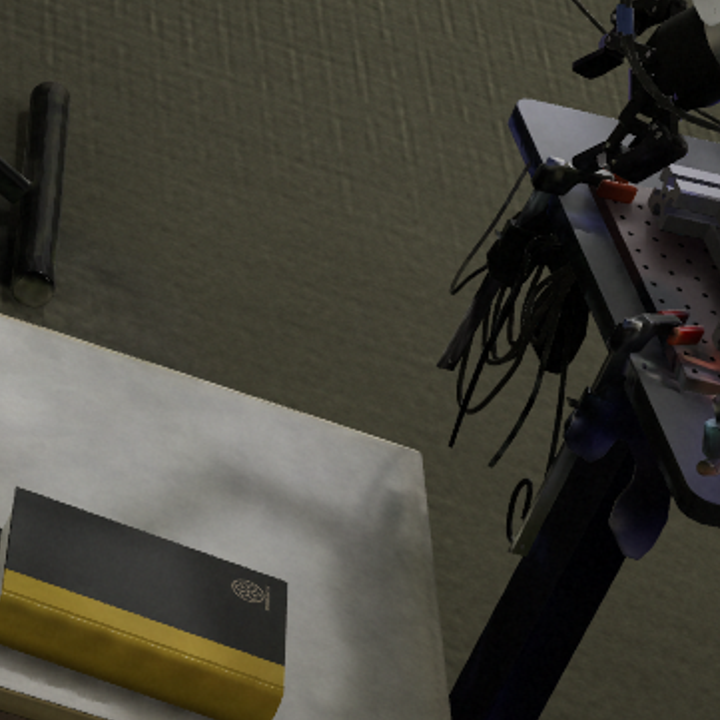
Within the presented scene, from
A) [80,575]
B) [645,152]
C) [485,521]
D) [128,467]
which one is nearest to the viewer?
[645,152]

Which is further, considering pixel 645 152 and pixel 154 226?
pixel 154 226

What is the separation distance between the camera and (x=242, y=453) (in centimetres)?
409.7

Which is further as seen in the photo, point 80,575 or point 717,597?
point 717,597

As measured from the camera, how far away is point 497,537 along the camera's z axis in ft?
16.590

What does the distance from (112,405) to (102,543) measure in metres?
0.297

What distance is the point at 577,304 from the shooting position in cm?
415.9

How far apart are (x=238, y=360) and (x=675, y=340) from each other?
129.8 cm

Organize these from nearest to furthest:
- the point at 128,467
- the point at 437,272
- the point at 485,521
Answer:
the point at 128,467, the point at 485,521, the point at 437,272

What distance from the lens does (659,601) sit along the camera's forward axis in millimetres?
5085

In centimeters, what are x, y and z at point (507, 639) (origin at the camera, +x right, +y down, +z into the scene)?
(13.3, 25.2, 420.0)

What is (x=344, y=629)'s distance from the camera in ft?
12.899

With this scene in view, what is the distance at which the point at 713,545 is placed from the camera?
5234 mm

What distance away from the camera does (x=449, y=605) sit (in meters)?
4.903

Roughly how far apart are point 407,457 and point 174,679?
1.815ft

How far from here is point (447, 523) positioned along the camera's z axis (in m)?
5.038

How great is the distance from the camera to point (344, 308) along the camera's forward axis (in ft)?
17.508

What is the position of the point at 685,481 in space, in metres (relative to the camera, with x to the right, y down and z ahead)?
(0.263, 0.099, 3.766)

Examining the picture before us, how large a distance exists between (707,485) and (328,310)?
1584mm

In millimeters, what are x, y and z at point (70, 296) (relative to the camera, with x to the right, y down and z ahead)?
(-318, -70, 5108)

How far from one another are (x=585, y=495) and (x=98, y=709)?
0.609m

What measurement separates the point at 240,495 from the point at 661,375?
399 mm

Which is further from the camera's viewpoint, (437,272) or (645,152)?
(437,272)
